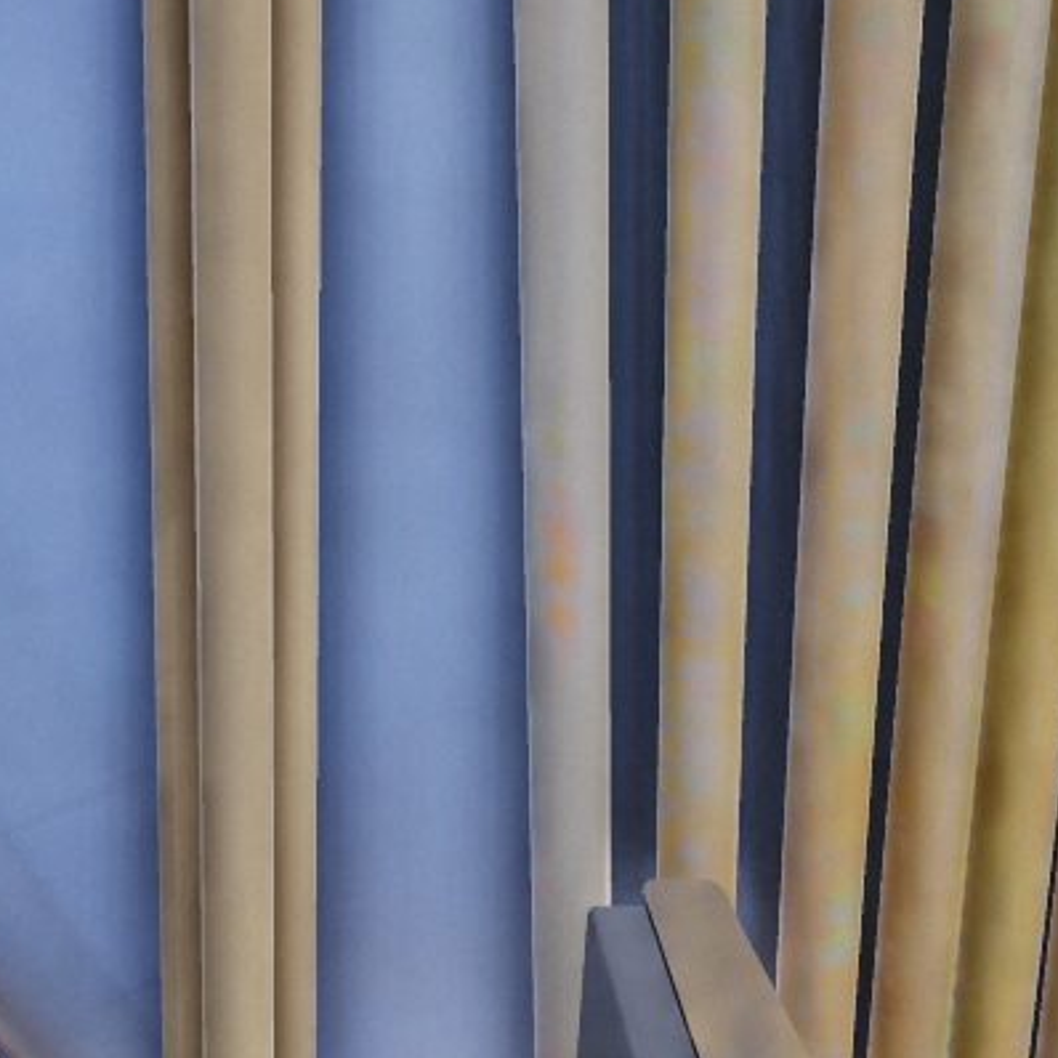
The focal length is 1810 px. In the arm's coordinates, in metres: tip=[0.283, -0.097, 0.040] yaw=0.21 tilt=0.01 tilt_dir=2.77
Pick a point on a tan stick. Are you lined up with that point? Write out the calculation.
Tan stick: at (867, 176)
Spot straight below the gripper: (254, 448)
Error right in the image ≈ 0.063 m
Error up in the image ≈ 0.028 m
Image right, in the arm's axes = (cos(yaw), sin(yaw)) = (cos(0.21), sin(0.21)) = (0.978, 0.208)
Image up, in the arm's axes = (-sin(yaw), cos(yaw)) = (-0.208, 0.978)
Move = error right * image right + error up * image up = 0.063 * (0.978, 0.208) + 0.028 * (-0.208, 0.978) = (0.056, 0.040) m
New position = tip + move = (0.283, -0.097) + (0.056, 0.040) = (0.339, -0.057) m
Distance to move = sqrt(0.056^2 + 0.040^2) = 0.069 m
Lined up (within 0.02 m)? 0.069 >= 0.02, so no
